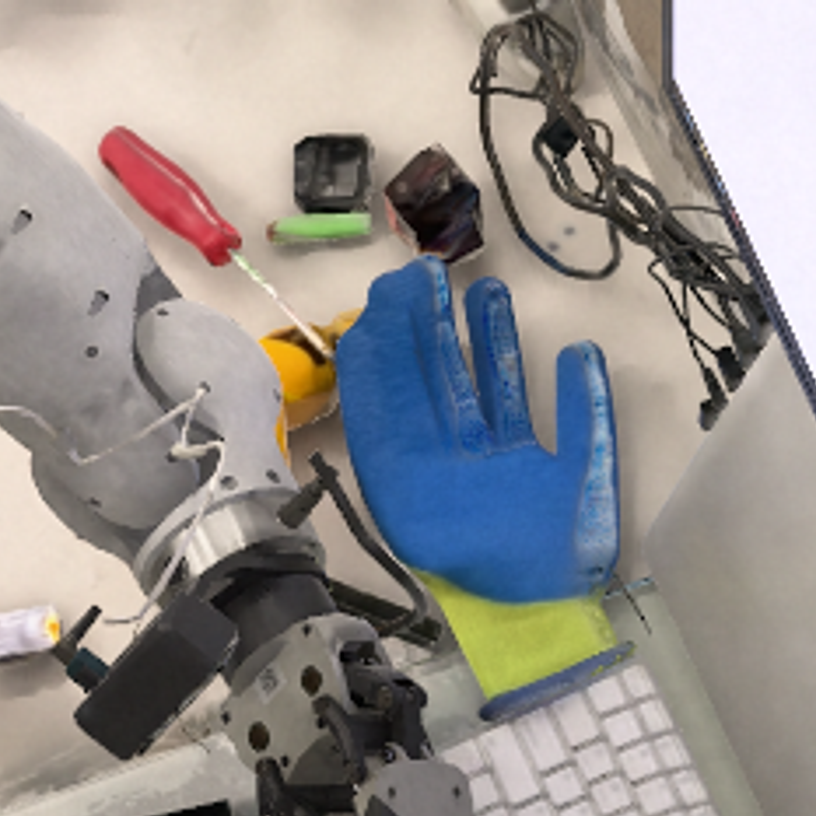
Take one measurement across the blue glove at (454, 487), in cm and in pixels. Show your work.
Real size ≈ 13.0 cm
Endpoints: (364, 506), (617, 455)
Size in the image = √((617 - 364)² + (506 - 455)²) = 258 px
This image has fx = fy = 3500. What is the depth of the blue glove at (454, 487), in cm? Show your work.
Depth = focal length · real size / size in the image = 3500 · 13.0 / 258 = 176.4 cm
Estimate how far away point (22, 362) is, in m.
1.469
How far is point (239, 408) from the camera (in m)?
1.509
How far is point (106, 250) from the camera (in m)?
1.487
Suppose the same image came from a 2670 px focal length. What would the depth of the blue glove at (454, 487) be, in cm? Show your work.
Depth = focal length · real size / size in the image = 2670 · 13.0 / 258 = 134.5 cm
